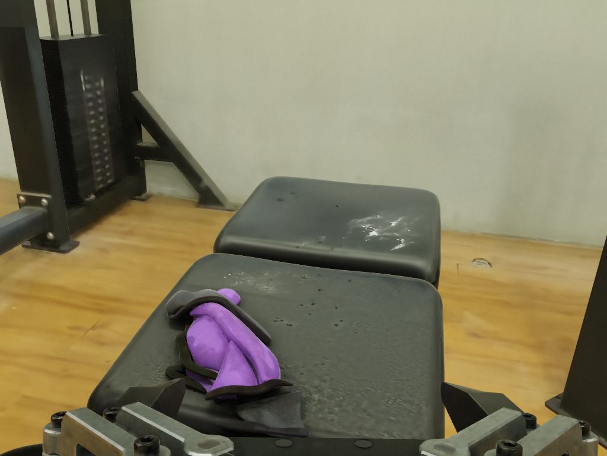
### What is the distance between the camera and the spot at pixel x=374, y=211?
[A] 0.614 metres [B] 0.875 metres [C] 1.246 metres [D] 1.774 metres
A

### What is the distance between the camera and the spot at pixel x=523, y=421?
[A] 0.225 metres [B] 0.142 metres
B

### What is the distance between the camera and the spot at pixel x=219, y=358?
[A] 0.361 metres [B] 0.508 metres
A

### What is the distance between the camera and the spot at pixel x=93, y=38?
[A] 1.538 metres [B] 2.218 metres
A

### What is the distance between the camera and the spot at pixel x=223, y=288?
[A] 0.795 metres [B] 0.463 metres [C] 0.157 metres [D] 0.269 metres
B

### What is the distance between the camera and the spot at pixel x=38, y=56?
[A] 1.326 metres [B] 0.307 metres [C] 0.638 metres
A

